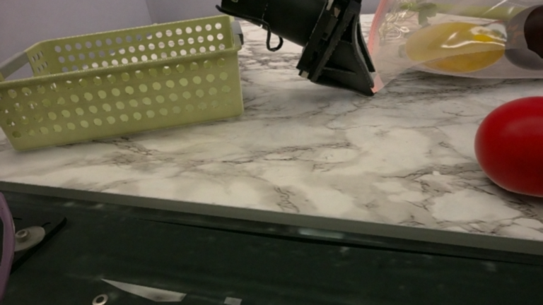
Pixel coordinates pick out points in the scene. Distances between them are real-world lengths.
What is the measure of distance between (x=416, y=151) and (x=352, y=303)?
0.619ft

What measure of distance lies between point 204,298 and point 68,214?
0.17 m

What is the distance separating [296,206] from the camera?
328mm

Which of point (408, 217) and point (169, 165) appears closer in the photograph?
point (408, 217)

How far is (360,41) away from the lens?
0.48 meters

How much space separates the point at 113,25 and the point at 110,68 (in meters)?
0.59

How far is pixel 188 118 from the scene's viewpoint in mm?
482

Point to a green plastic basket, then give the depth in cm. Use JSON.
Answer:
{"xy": [114, 100], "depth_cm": 45.9}

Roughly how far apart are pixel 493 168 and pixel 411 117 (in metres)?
0.15

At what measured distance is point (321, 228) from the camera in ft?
1.05

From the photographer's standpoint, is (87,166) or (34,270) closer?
(34,270)

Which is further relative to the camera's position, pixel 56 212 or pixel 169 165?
pixel 169 165

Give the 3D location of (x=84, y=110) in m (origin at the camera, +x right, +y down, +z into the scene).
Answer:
(-0.207, -0.047, 0.460)

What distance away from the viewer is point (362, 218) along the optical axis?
307mm

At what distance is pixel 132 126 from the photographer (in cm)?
47.8

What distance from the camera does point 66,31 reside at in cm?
82.9

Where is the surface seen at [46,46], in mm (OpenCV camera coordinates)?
(-330, -155, 607)

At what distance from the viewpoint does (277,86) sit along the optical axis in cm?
57.3
